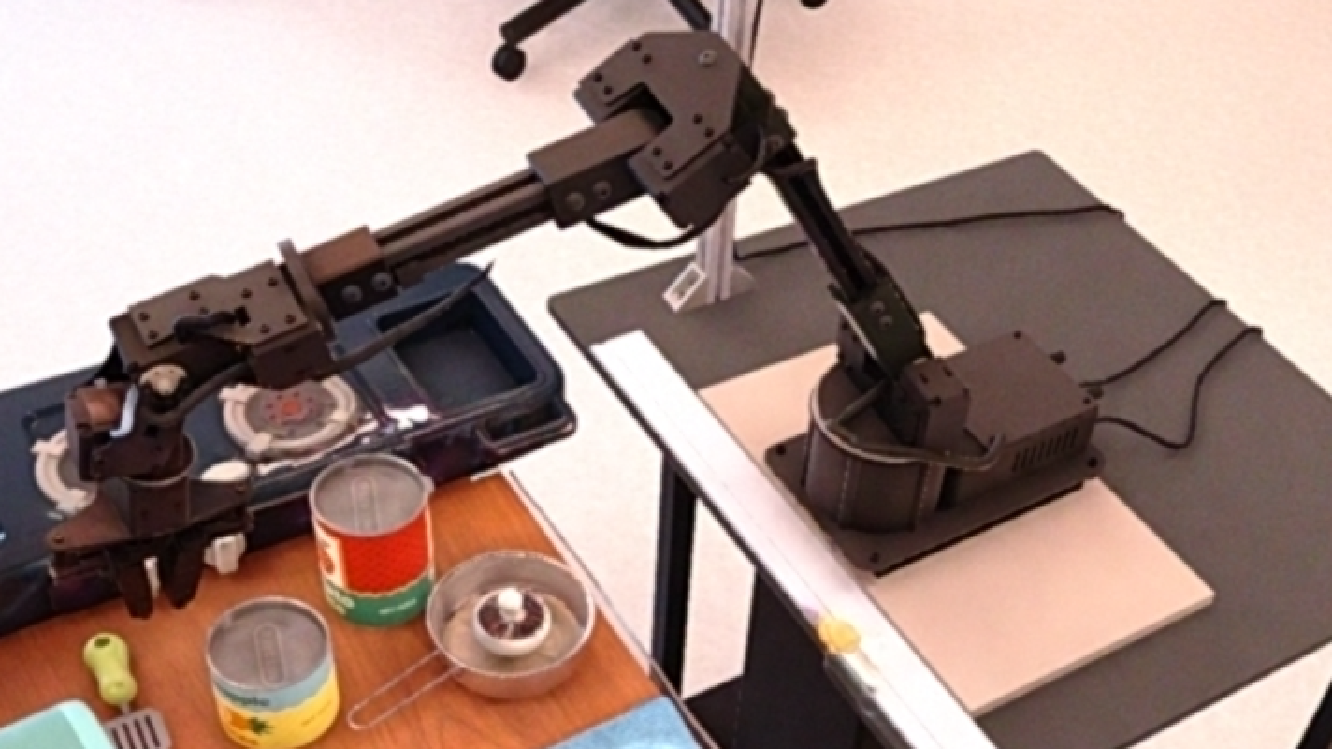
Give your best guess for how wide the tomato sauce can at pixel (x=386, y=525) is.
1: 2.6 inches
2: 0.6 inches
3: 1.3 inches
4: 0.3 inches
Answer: 1
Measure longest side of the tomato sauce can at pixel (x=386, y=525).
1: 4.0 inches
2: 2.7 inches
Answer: 1
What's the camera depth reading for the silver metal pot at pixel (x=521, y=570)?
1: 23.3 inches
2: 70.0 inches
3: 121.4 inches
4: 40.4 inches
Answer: 4
